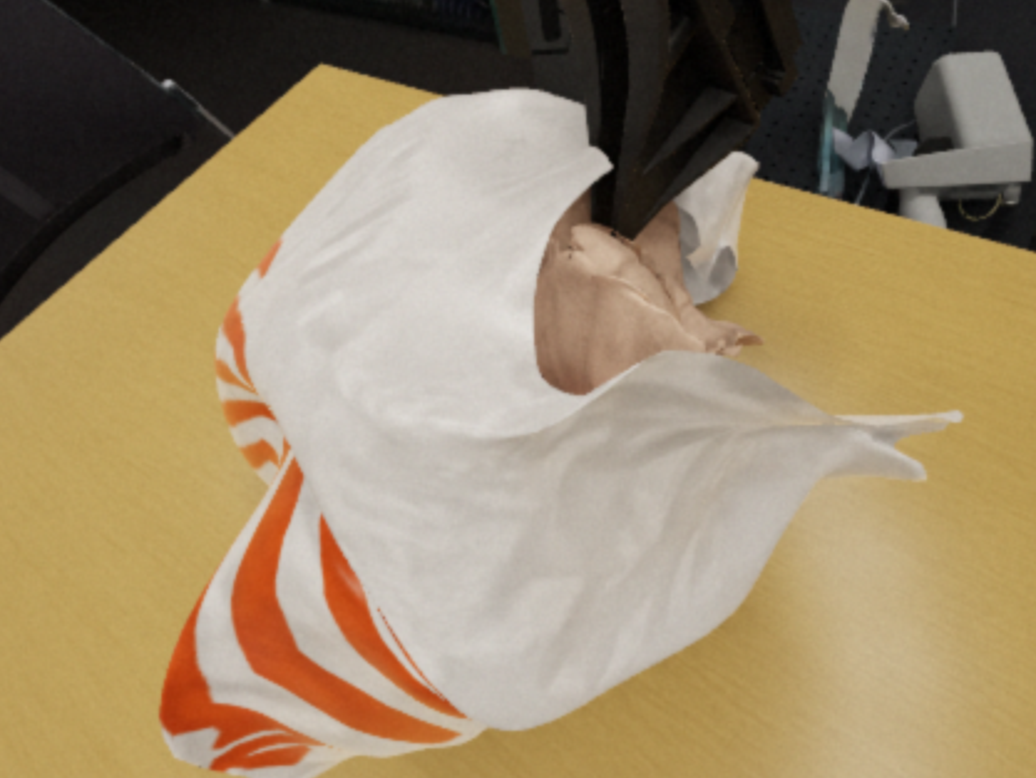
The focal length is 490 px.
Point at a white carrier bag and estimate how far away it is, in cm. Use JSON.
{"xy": [388, 543], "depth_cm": 13.0}
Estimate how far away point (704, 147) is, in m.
0.228
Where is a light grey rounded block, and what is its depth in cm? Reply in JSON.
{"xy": [970, 150], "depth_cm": 51.3}
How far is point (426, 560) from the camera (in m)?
0.130
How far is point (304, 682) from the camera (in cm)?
17.5
